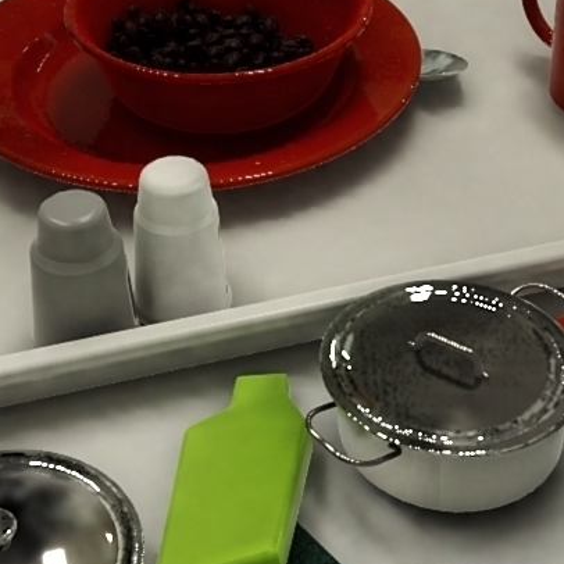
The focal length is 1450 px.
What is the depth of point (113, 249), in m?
0.59
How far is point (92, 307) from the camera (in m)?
0.59
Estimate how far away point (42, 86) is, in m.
0.81
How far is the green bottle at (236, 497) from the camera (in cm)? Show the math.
Real size: about 4.6 cm
Edges: (173, 484), (298, 511)
Apparent size = sqrt((298 - 173)^2 + (511 - 484)^2) = 128 px
Distance from the camera = focal length * real size / apparent size = 1450 * 4.6 / 128 = 52.1 cm
